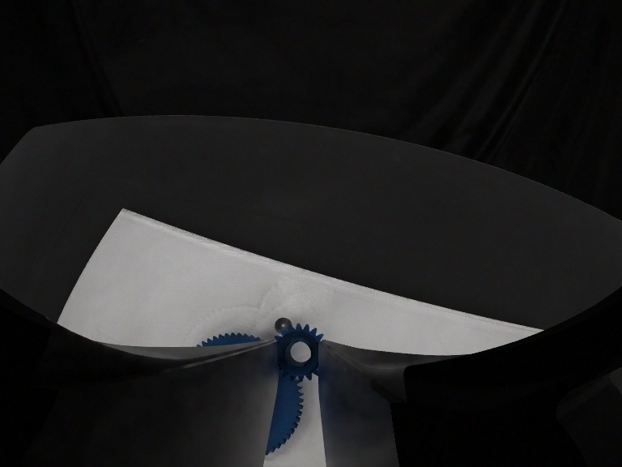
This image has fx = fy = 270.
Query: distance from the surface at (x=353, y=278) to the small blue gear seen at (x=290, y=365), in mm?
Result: 81
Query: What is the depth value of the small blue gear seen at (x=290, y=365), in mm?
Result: 80
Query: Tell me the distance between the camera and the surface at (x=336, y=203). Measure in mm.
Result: 182
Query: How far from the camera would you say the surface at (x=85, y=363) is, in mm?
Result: 11
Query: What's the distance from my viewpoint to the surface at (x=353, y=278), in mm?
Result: 152
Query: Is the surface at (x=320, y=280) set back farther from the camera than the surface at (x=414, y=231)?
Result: no
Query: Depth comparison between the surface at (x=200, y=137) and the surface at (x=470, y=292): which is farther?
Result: surface at (x=200, y=137)
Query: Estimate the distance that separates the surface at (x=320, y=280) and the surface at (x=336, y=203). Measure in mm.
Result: 60
